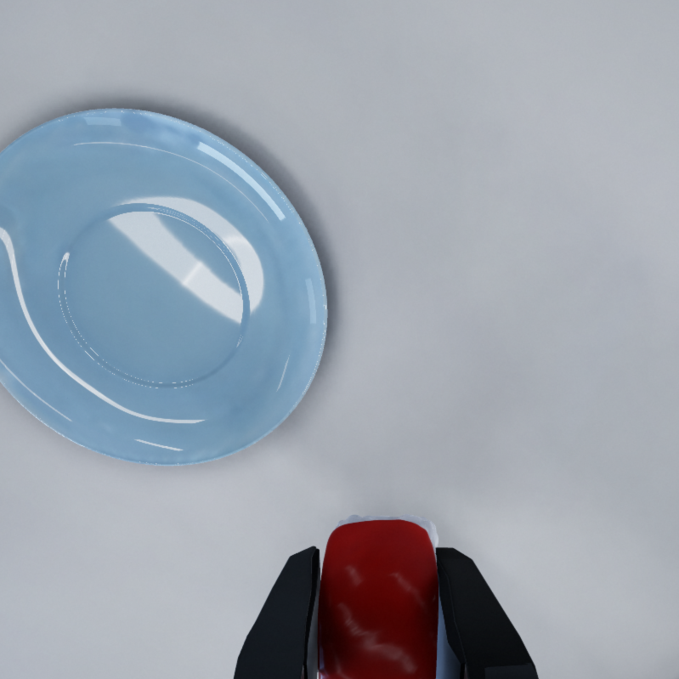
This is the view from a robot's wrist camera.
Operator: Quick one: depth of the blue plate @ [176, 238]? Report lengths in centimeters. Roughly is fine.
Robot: The blue plate @ [176, 238] has a depth from the camera of 15 cm.
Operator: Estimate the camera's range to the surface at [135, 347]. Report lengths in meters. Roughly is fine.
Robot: Measured from the camera, the surface at [135, 347] is 0.16 m away.
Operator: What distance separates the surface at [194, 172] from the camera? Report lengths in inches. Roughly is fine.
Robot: The surface at [194, 172] appears at a camera distance of 6 in.
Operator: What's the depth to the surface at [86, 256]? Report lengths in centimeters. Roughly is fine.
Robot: In this image, the depth of the surface at [86, 256] is roughly 15 cm.
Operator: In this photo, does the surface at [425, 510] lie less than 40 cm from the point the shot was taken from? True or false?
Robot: true
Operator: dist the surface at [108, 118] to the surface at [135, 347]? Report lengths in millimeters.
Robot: Measured point to point, the surface at [108, 118] and the surface at [135, 347] are 59 mm apart.
